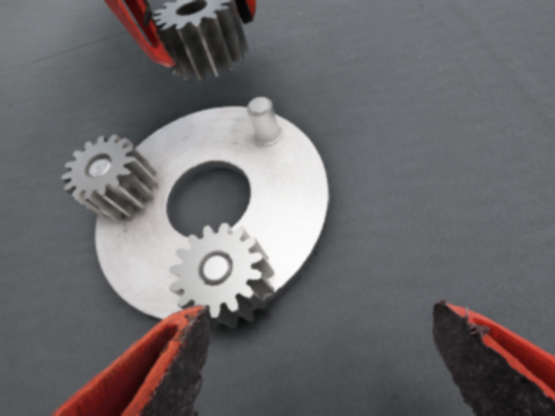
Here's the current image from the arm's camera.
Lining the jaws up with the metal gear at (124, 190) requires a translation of 0.094 meters to the left and 0.020 meters up.
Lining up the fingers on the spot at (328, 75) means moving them 0.020 meters to the right and 0.086 meters up.
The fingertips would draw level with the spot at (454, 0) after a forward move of 0.201 meters.
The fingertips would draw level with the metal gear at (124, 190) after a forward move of 0.101 meters.
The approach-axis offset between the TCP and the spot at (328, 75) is 0.174 meters.
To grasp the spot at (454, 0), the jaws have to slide right.
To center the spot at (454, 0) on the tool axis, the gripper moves 0.114 meters to the right and 0.142 meters up.
